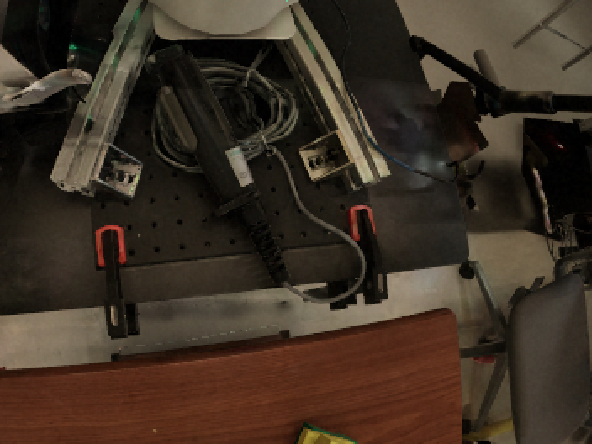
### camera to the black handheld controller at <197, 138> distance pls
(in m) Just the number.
0.350

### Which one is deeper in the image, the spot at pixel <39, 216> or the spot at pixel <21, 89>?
spot at pixel <39, 216>

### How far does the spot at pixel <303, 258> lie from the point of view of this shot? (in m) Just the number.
0.416

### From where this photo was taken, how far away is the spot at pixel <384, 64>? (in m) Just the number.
0.520

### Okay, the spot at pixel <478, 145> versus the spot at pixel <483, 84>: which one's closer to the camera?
spot at pixel <483, 84>

